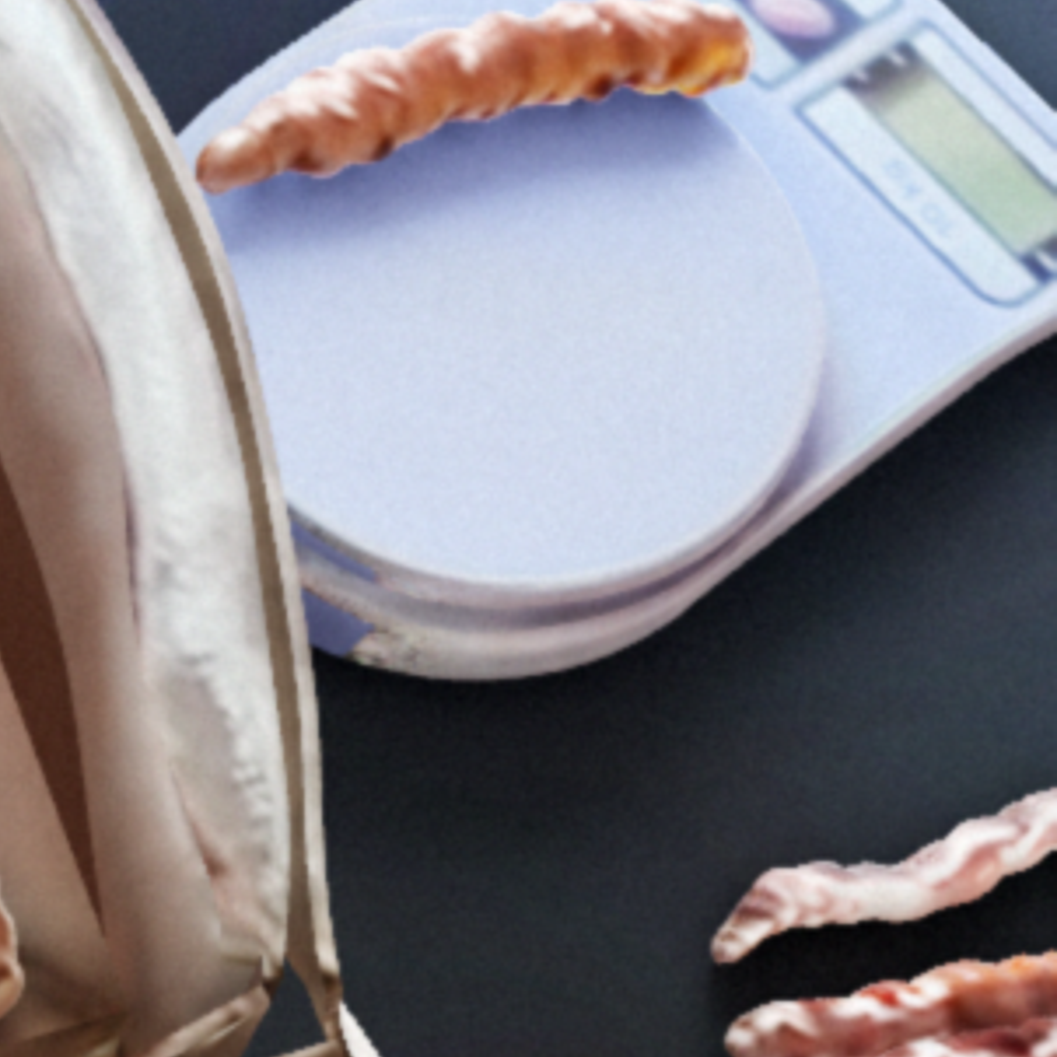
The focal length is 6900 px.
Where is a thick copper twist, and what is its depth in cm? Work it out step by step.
Pixel: (673, 36)
Edges: (213, 136), (744, 22)
Apparent span = √((744 - 213)² + (136 - 22)²) = 543 px
Physical span ≈ 11.6 cm
Depth = focal length × physical span / apparent span = 6900 × 11.6 / 543 = 147.4 cm
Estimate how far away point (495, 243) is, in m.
1.427
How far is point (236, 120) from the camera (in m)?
1.433
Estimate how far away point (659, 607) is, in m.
1.411
